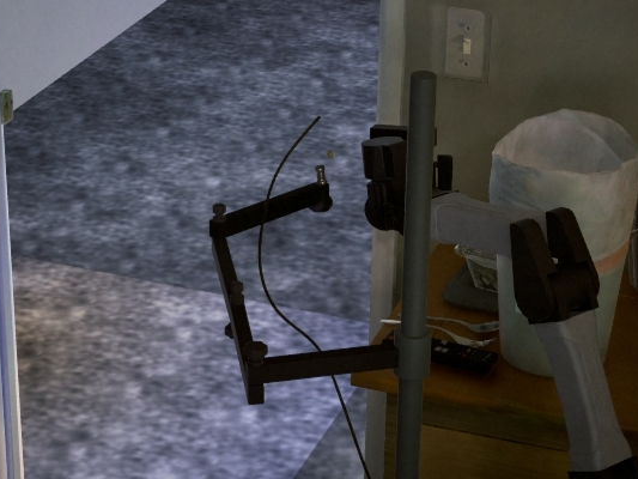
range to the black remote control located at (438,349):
2.77 metres
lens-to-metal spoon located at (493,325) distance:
2.87 metres
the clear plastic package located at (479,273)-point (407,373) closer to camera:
Point (407,373)
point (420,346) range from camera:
2.23 metres
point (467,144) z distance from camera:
3.10 metres
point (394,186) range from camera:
2.58 metres
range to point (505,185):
2.63 metres
